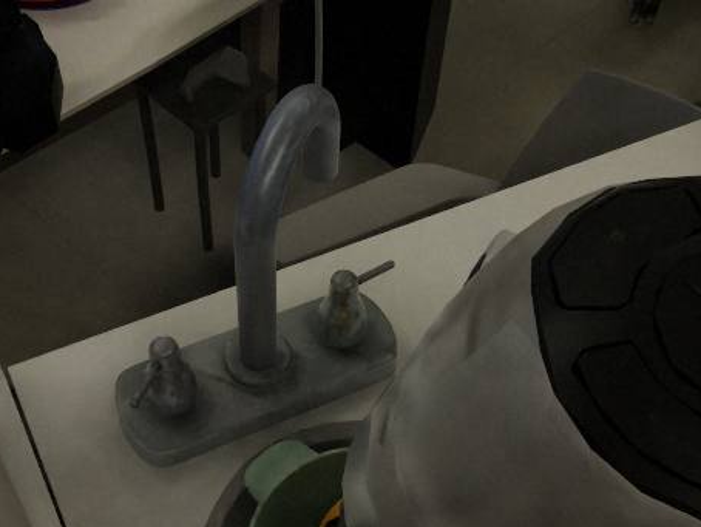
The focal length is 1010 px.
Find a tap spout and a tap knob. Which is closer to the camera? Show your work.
Tap spout: at (303, 121), depth ≈ 45.3 cm
Tap knob: at (342, 325), depth ≈ 53.6 cm
Compare the depths: 45.3 < 53.6
Closer: tap spout
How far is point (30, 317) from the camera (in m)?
1.643
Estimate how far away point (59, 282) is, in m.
1.693
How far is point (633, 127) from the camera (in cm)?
91.2
